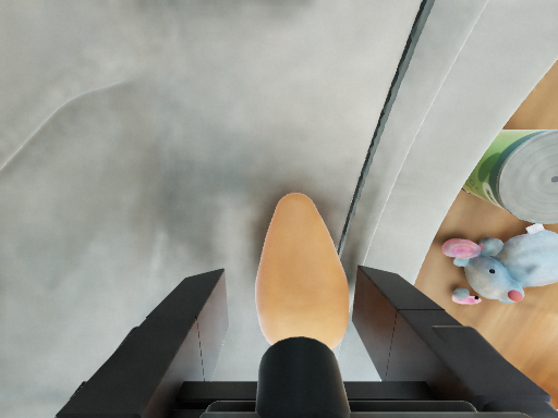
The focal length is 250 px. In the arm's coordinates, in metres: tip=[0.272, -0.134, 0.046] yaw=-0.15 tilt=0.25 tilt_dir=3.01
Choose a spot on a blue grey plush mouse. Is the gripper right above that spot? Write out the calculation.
Blue grey plush mouse: pixel (492, 281)
Spot straight below the gripper: (298, 272)
Error right in the image: about 0.115 m
Error up in the image: about -0.035 m
Image right, in the arm's axes = (cos(yaw), sin(yaw)) = (cos(-0.15), sin(-0.15)) = (0.989, -0.149)
Image up, in the arm's axes = (-sin(yaw), cos(yaw)) = (0.149, 0.989)
Move = error right * image right + error up * image up = 0.115 * (0.989, -0.149) + (-0.035) * (0.149, 0.989) = (0.109, -0.052) m
Target = tip + move = (0.272, -0.134) + (0.109, -0.052) = (0.381, -0.186) m
Distance to move = sqrt(0.109^2 + (-0.052)^2) = 0.121 m
Lined up (within 0.02 m)? 0.121 >= 0.02, so no
